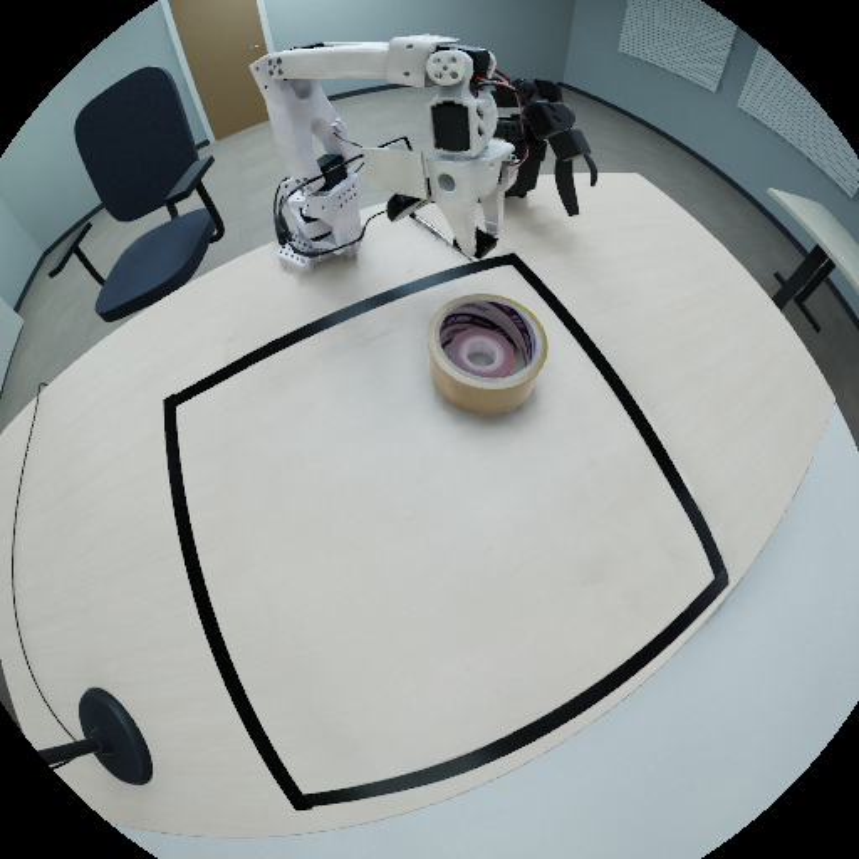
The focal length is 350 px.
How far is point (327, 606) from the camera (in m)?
0.226
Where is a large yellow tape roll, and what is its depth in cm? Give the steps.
Pixel: (460, 383)
Edges: (428, 354), (546, 354)
Size in the image = 546 - 428 = 118 px
Actual size ~ 9.1 cm
Distance from the camera = focal length * actual size / size in the image = 350 * 9.1 / 118 = 27.0 cm
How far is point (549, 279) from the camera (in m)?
0.346
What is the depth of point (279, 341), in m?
0.319
